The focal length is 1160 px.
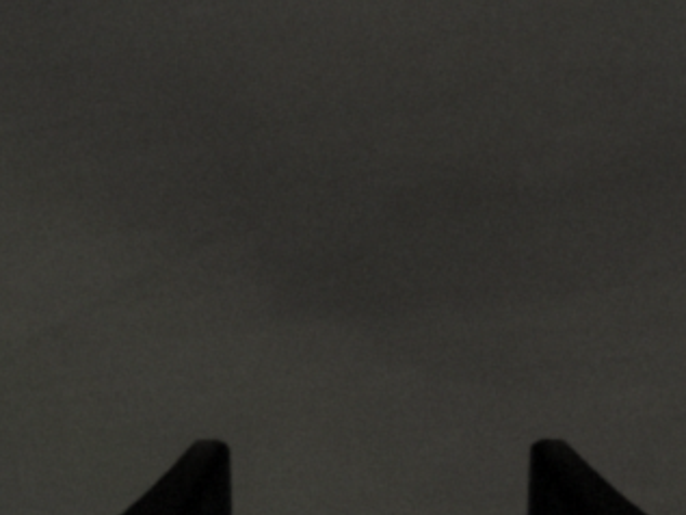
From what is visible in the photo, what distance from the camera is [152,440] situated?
0.926 feet

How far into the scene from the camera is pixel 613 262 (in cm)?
23.9

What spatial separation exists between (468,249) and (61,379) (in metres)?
0.099

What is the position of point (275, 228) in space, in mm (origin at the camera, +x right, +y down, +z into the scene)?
(-14, -6, 235)

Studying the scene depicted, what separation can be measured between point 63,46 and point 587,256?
112mm

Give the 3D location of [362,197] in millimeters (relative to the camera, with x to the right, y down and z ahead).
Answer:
(4, -12, 229)

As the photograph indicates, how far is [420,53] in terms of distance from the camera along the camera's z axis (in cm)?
20.6

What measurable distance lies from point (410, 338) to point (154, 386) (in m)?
0.060

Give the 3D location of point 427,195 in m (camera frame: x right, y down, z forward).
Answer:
(0.017, -0.012, 0.229)

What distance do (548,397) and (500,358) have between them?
17 mm

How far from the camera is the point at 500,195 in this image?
22.8 cm

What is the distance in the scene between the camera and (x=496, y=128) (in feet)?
0.712

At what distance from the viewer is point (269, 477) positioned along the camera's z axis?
0.291 meters

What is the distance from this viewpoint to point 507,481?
28.9 cm

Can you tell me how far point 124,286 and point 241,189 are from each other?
3.8 centimetres

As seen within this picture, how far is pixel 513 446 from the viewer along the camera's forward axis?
280 millimetres

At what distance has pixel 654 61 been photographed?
206mm
